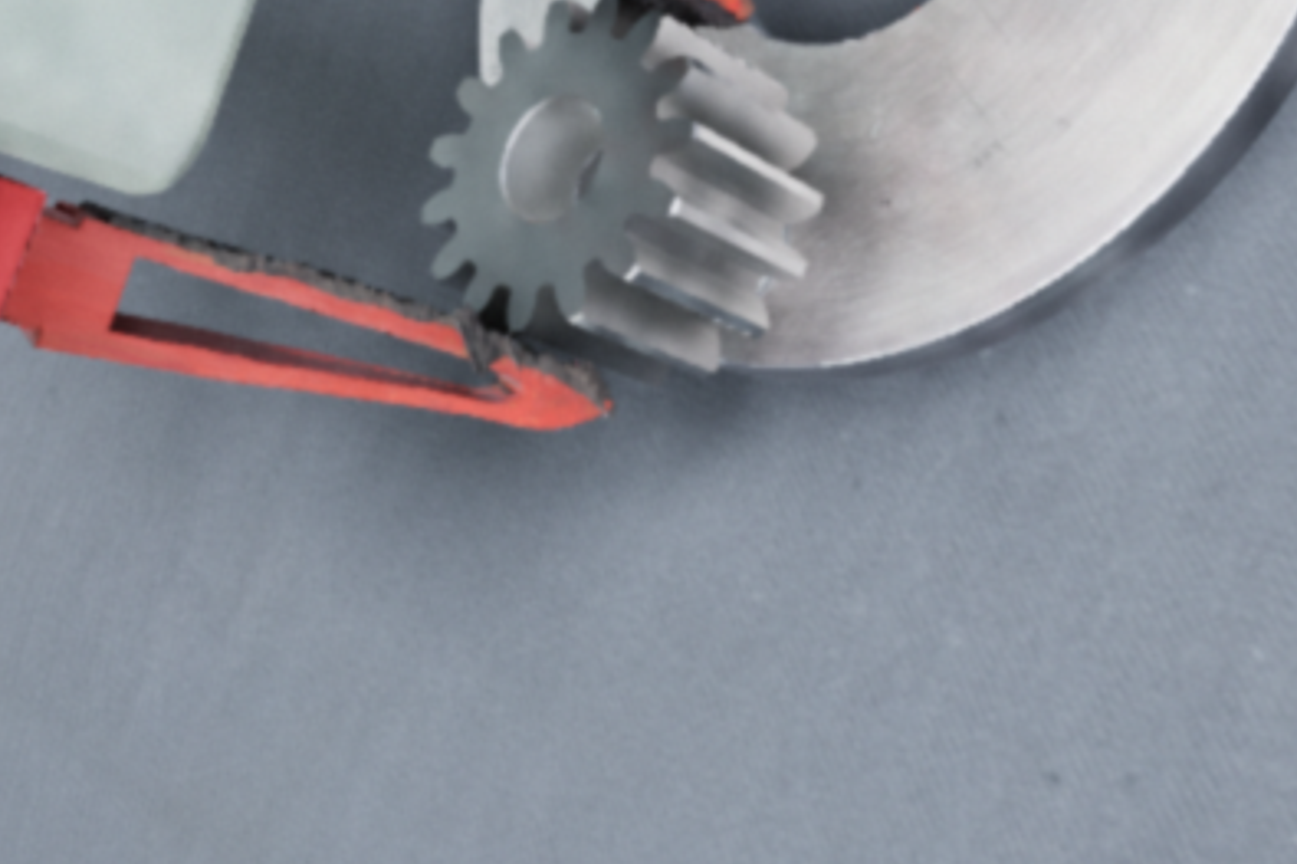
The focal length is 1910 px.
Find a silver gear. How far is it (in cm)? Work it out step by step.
Location: (671, 162)
Opposite edges: (469, 123), (804, 271)
Size in pixels = sqrt((804 - 469)^2 + (271 - 123)^2) = 366 px
Real size: about 4.4 cm
Distance = focal length * real size / size in pixels = 1910 * 4.4 / 366 = 23.0 cm
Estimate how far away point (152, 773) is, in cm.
29.9
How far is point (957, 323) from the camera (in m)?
0.223
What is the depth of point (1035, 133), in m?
0.225
